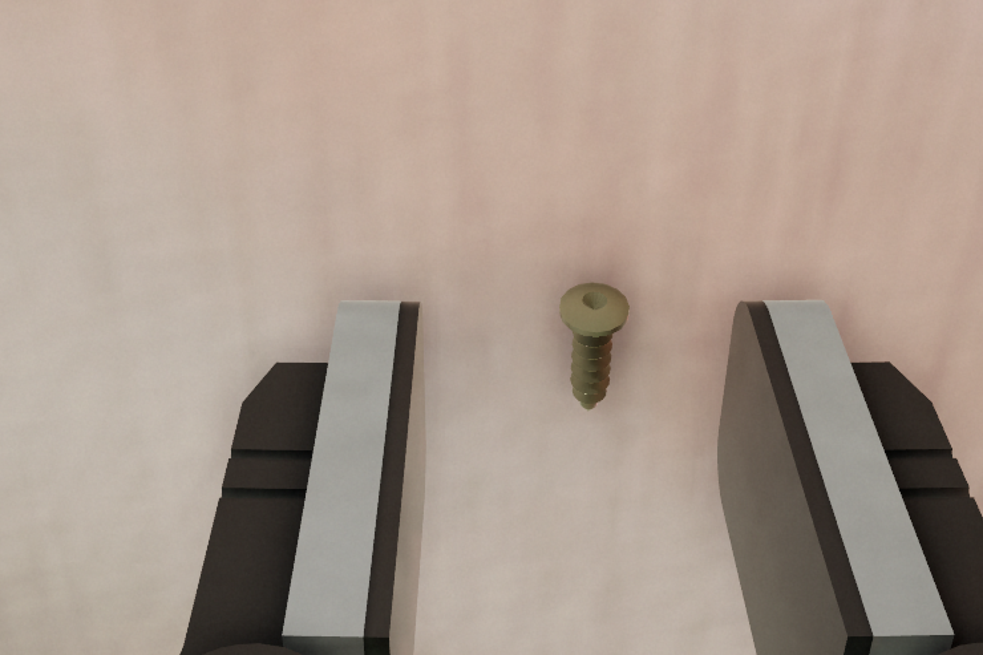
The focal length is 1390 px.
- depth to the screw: 5 inches
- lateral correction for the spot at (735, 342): right
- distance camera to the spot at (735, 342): 5 inches
